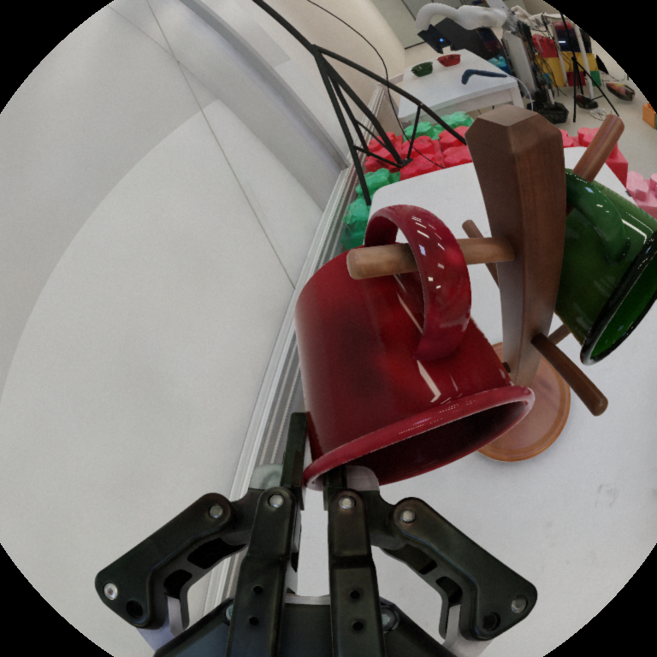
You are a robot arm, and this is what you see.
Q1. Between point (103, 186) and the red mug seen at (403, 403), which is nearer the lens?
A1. the red mug seen at (403, 403)

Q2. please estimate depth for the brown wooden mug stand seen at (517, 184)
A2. 5.3 cm

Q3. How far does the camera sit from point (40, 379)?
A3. 23.0 cm

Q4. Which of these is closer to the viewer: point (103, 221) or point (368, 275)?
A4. point (368, 275)

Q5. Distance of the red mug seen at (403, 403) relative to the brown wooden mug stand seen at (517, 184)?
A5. 6.9 cm

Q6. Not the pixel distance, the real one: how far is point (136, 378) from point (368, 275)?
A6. 45.3 cm

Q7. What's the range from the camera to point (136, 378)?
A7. 36.8 cm

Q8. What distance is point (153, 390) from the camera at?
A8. 39.1 cm

